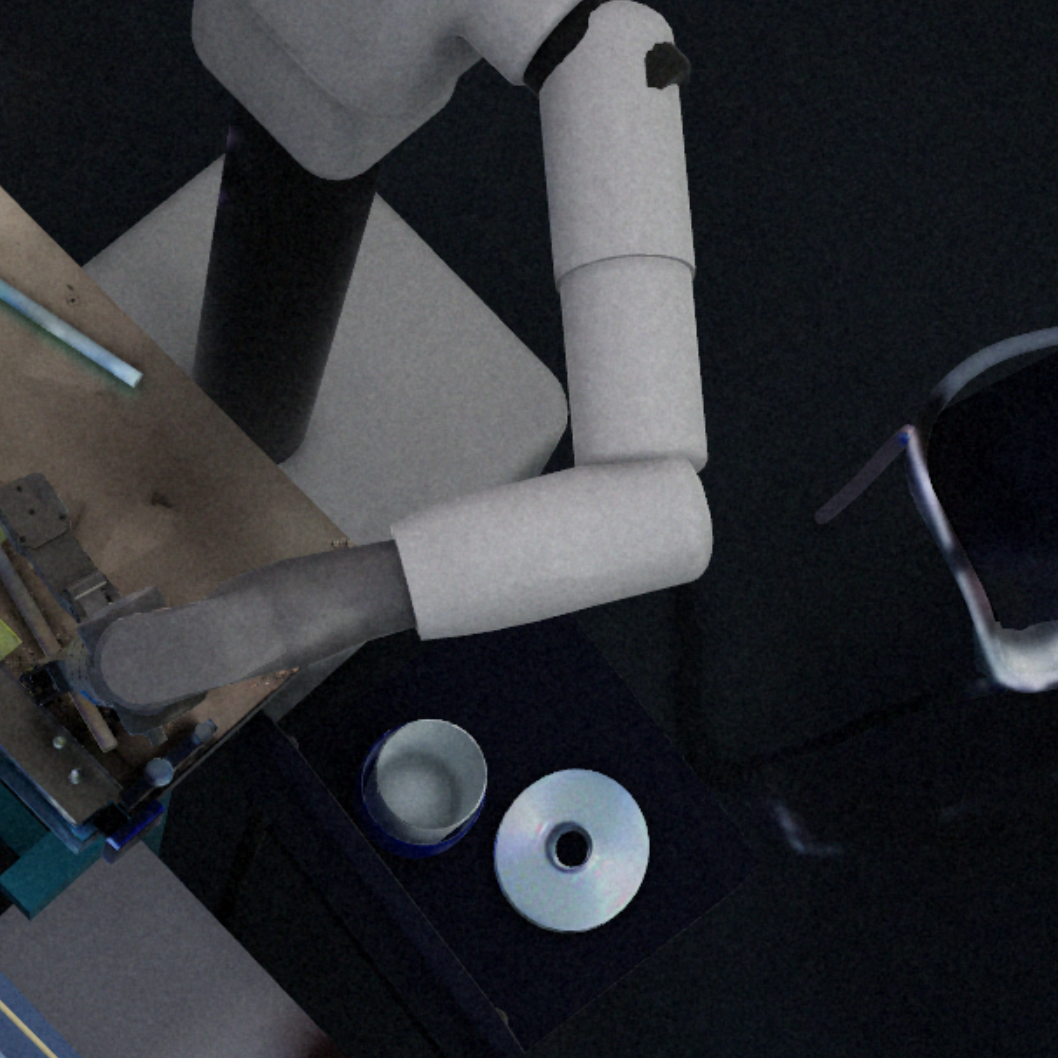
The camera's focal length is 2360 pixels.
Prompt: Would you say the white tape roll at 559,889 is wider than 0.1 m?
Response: yes

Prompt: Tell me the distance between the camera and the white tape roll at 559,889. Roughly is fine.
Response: about 2.2 m

